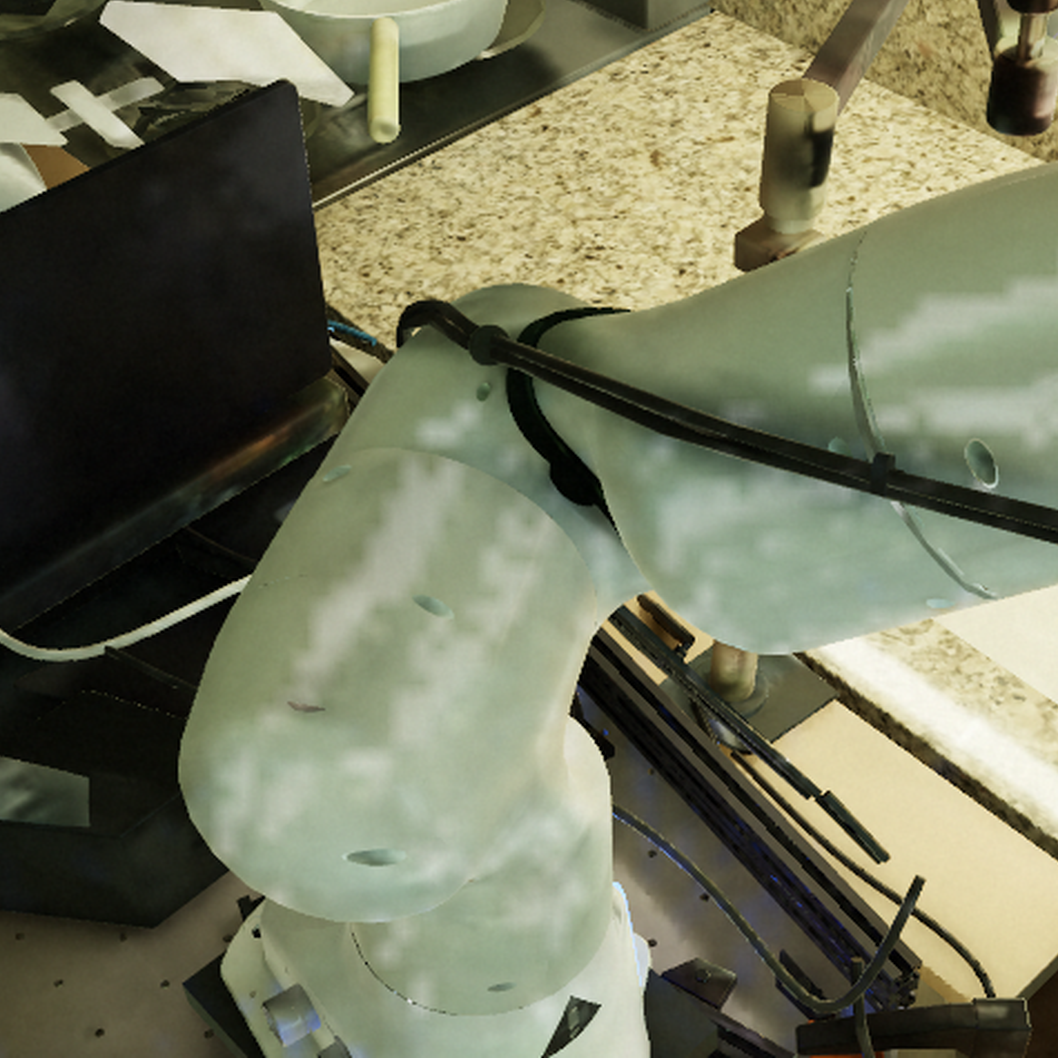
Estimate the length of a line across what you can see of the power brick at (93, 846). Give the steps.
Actual span ≈ 12.4 cm
Endpoints: (22, 730), (143, 928)
Apparent span = √((143 - 22)² + (928 - 730)²) = 232 px
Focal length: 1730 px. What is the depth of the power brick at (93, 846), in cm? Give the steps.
Depth = focal length · actual span / apparent span = 1730 · 12.4 / 232 = 92.5 cm
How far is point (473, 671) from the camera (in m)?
0.51
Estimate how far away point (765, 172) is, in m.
0.78
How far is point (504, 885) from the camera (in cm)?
61.1
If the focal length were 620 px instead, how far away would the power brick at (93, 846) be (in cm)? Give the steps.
Depth = focal length · actual span / apparent span = 620 · 12.4 / 232 = 33.1 cm
